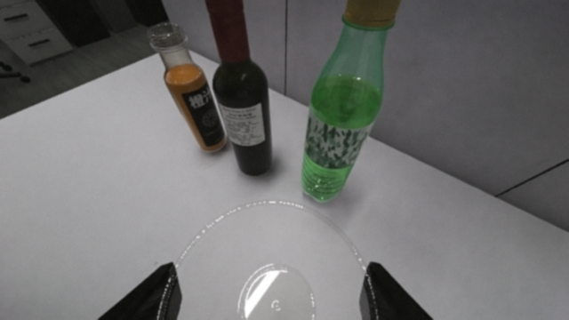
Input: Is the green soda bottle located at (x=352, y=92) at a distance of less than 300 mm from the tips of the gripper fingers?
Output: yes
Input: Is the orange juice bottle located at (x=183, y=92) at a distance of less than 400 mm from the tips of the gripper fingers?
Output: yes
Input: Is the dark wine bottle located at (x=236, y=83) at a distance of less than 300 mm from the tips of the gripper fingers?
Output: yes
